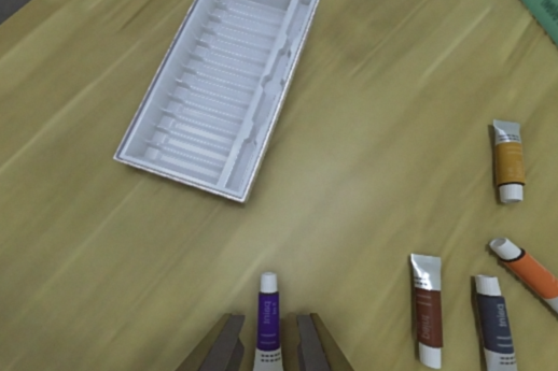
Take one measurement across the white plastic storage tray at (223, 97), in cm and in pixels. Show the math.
Actual size ≈ 9.6 cm
Opposite edges: (164, 57), (284, 100)
Size in pixels = √((284 − 164)² + (100 − 57)²) = 127 px
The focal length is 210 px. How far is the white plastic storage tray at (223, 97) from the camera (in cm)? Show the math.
Depth = focal length × actual size ÷ size in pixels = 210 × 9.6 ÷ 127 = 15.9 cm
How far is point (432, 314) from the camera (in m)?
0.124
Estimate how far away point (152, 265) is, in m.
0.141
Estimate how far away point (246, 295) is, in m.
0.137
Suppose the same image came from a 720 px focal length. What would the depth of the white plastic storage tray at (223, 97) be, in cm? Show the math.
Depth = focal length × actual size ÷ size in pixels = 720 × 9.6 ÷ 127 = 54.4 cm
